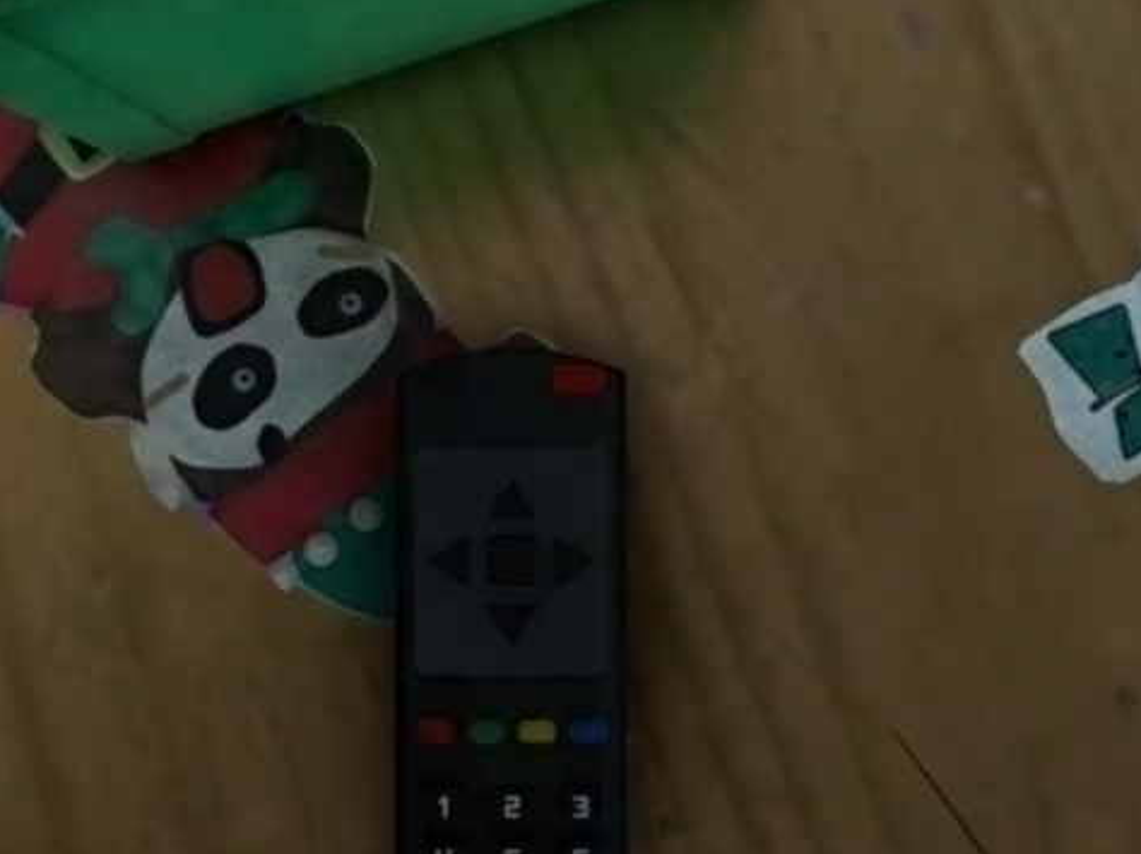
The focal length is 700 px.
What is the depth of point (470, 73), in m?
0.131
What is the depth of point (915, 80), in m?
0.130
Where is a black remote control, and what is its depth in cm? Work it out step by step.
Position in the image: (542, 487)
Edges: (394, 748), (630, 748)
Apparent size = 630 - 394 = 236 px
Real size ≈ 3.7 cm
Depth = focal length × real size / apparent size = 700 × 3.7 / 236 = 11.0 cm
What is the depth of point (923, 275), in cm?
12.8
